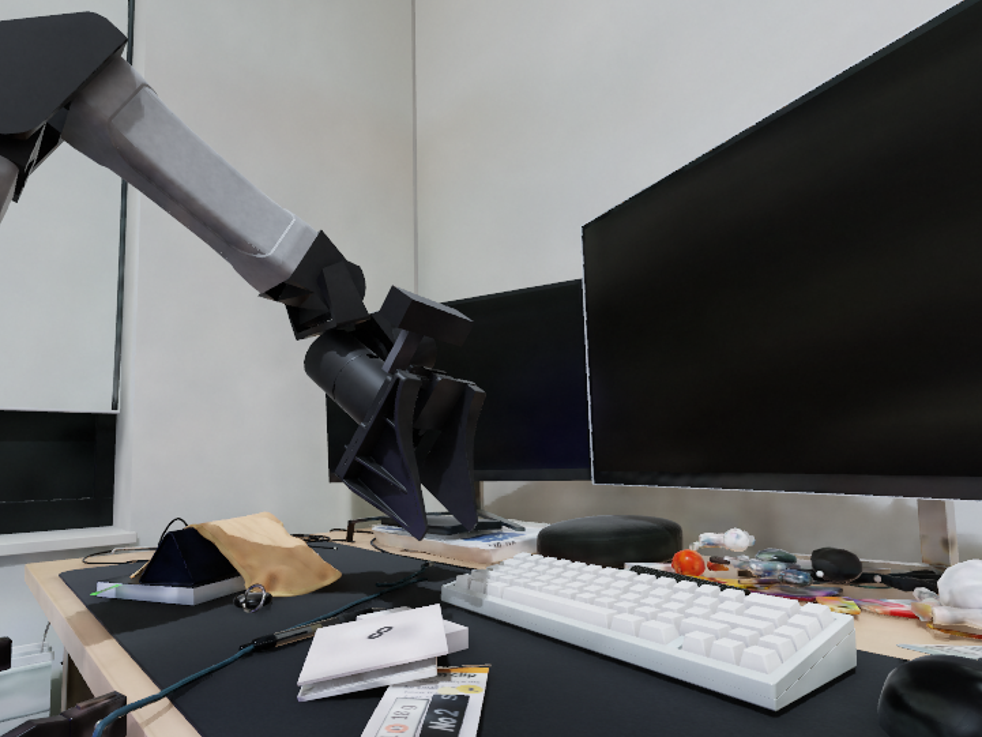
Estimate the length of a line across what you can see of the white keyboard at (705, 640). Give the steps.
Actual size ≈ 32.6 cm
Edge pixels: (441, 594), (852, 667)
Apparent size = √((852 − 441)² + (667 − 594)²) = 417 px
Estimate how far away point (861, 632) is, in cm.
47.7
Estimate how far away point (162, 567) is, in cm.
61.0
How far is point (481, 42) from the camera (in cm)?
144.5
